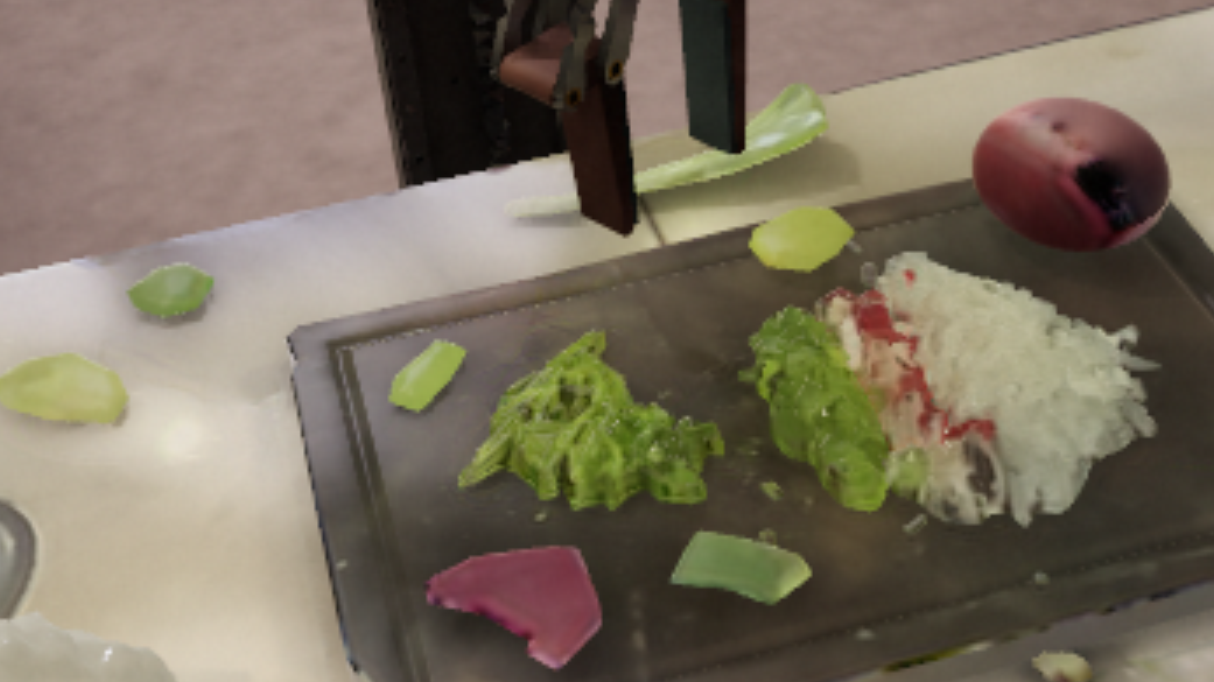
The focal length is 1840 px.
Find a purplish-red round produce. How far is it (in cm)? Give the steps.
Position in the image: (1037, 162)
Opposite edges: (972, 174), (1172, 174)
Size in the image = 1172 − 972 = 200 px
True size ≈ 6.8 cm
Depth = focal length × true size ÷ size in the image = 1840 × 6.8 ÷ 200 = 62.6 cm
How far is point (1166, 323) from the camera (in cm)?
62.2
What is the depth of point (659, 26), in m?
2.55
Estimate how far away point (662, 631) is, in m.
0.53
